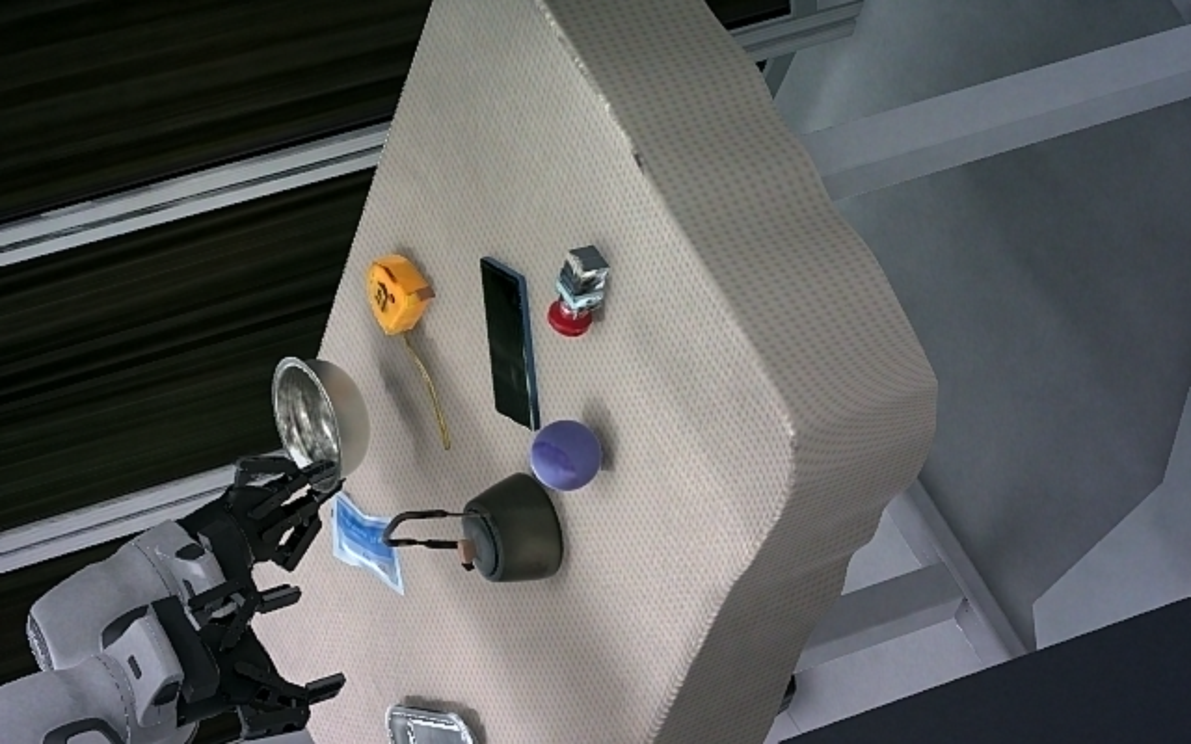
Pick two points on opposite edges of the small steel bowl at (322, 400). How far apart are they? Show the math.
Real span ≈ 12.0 cm
Edges: (303, 360), (342, 477)
Span in the image = √((342 − 303)² + (477 − 360)²) = 123 px
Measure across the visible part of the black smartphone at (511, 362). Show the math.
Real span ≈ 15.8 cm
Edges: (502, 262), (518, 424)
Span in the image = √((518 − 502)² + (424 − 262)²) = 163 px
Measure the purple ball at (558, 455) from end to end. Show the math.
Real span ≈ 6.3 cm
Edges: (530, 455), (601, 455)
Span in the image = 601 − 530 = 71 px
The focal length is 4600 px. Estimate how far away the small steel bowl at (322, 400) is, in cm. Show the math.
Depth = focal length × real span / span in the image = 4600 × 12.0 / 123 = 448.8 cm
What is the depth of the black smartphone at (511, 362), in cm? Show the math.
Depth = focal length × real span / span in the image = 4600 × 15.8 / 163 = 445.9 cm
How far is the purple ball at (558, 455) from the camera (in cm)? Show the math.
Depth = focal length × real span / span in the image = 4600 × 6.3 / 71 = 408.2 cm
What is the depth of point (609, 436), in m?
4.14
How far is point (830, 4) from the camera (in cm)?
498.3
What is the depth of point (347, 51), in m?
4.67
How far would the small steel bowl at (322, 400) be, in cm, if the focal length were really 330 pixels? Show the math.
Depth = focal length × real span / span in the image = 330 × 12.0 / 123 = 32.2 cm
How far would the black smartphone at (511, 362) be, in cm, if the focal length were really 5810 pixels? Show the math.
Depth = focal length × real span / span in the image = 5810 × 15.8 / 163 = 563.2 cm
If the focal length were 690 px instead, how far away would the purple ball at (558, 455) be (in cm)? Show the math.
Depth = focal length × real span / span in the image = 690 × 6.3 / 71 = 61.2 cm
